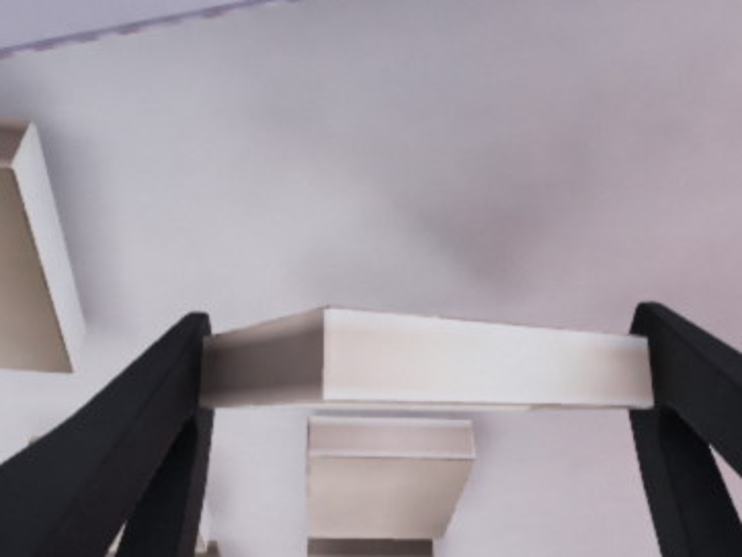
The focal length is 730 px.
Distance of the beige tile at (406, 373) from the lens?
7.9 centimeters
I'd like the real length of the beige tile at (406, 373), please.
6.1 centimeters
